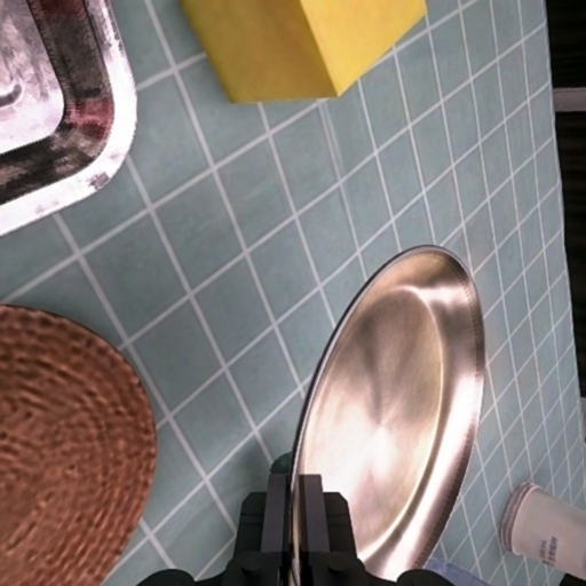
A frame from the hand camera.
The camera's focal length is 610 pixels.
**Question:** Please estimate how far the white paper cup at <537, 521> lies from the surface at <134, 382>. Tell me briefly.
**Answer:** ~47.9 centimetres

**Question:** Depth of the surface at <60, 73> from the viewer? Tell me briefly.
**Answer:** Roughly 23.4 centimetres from the viewpoint.

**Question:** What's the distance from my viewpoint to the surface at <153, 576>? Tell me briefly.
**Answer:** The camera is 13.5 centimetres from the surface at <153, 576>.

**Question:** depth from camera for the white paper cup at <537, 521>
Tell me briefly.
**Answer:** Around 59.8 centimetres.

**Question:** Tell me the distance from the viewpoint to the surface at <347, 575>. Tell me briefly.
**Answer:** 13.6 centimetres from the camera.

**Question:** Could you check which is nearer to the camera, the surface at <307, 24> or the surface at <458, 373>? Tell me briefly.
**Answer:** That's the surface at <307, 24>.

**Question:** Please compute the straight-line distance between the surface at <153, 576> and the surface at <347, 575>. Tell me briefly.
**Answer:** Just about 4.3 centimetres.

